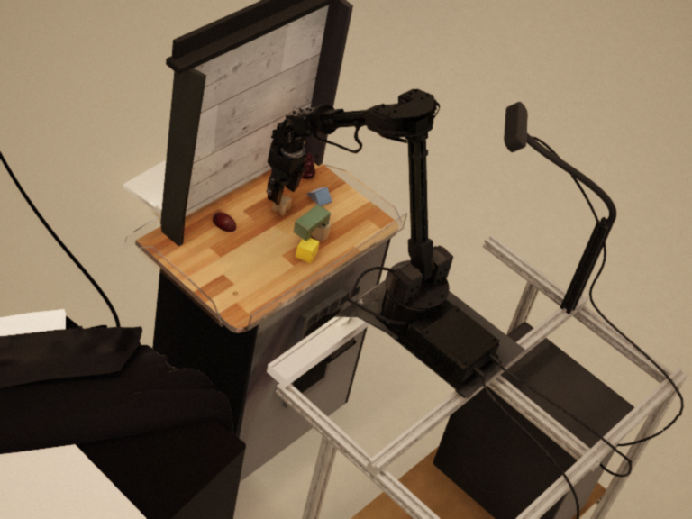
the black jacket at (122,372)–the yellow block at (308,252) distance: 0.38 m.
estimated depth of point (542,473): 2.07 m.
camera-to-yellow block at (308,252) distance: 2.07 m.
point (81,458)–the green arch block at (312,221) distance: 0.56 m.
